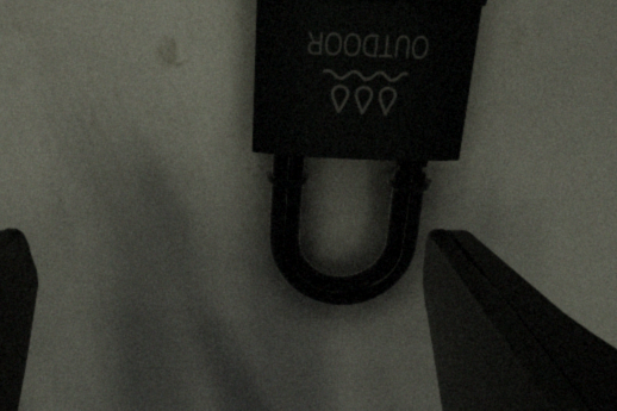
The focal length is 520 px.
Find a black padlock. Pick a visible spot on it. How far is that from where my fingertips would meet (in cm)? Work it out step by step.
Where the fingertips would meet: pixel (241, 295), depth: about 10.3 cm
Black padlock: pixel (391, 39), depth: about 12.4 cm
Forward = object depth - fingertip depth = 12.4 - 10.3 = 2.1 cm
Right of the fingertips: about 3.5 cm
Down from the fingertips: about -5.7 cm
Straight-line distance = sqrt(forward^2 + right^2 + down^2) = sqrt(2.1^2 + 3.5^2 + (-5.7)^2) = 7.0 cm
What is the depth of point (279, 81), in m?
0.129
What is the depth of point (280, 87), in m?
0.129
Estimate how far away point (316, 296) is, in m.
0.152
